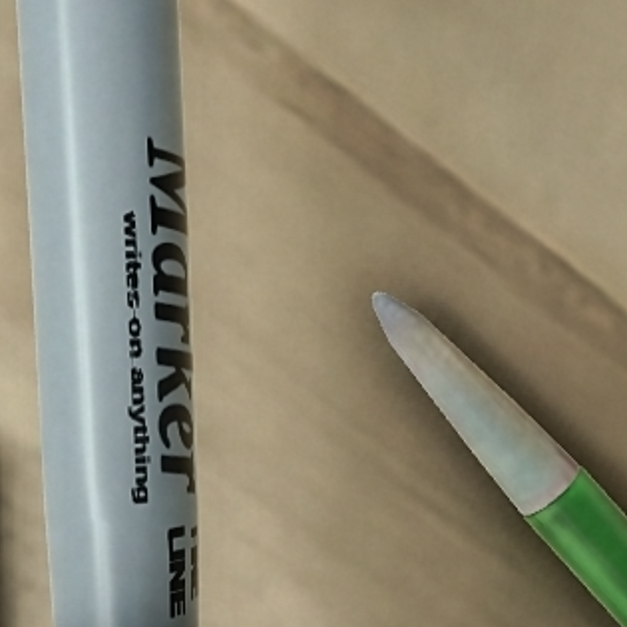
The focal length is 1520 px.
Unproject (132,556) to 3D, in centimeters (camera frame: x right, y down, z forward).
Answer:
(-1.5, 2.0, 12.3)

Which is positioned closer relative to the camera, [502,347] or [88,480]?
[88,480]

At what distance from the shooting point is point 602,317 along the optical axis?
0.565 ft

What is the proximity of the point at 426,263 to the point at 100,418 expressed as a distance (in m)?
0.058

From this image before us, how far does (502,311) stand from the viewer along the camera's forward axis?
0.563 feet

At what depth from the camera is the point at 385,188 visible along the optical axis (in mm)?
170

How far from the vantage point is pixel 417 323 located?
165 millimetres

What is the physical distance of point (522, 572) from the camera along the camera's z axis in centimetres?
17.3

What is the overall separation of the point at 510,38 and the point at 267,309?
0.131 ft

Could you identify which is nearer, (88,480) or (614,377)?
(88,480)

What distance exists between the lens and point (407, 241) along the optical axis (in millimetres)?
171

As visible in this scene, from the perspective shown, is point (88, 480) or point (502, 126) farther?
point (502, 126)

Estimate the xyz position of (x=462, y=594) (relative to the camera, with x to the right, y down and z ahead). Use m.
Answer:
(0.017, 0.032, 0.173)

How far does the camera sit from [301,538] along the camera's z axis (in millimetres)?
172

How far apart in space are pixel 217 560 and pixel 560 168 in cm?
5.8

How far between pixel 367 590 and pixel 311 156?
50 mm

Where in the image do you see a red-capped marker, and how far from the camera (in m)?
(116, 297), 0.123 m

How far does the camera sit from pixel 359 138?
170 millimetres
